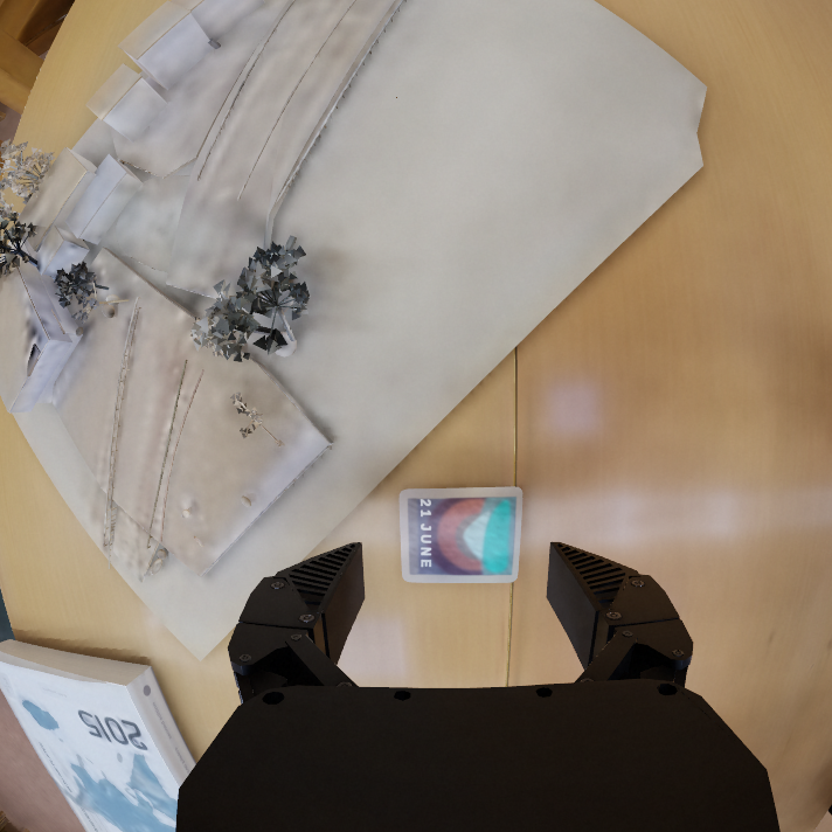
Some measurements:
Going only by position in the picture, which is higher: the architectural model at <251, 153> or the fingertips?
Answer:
In the picture, the architectural model at <251, 153> appears higher than the fingertips.
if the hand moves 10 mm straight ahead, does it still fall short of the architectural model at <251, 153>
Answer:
yes
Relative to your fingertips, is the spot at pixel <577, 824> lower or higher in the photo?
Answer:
The spot at pixel <577, 824> is lower in the photo.
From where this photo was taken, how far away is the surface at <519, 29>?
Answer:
Its depth is about 199 mm.
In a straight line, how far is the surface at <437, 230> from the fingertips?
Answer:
166 mm from the fingertips.
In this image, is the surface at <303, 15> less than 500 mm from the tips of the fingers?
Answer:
yes
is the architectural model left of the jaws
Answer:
yes
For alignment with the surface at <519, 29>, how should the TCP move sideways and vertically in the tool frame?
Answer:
I'd say 43 mm to the right and 319 mm up.
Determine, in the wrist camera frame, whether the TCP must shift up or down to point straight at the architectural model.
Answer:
The answer is up.
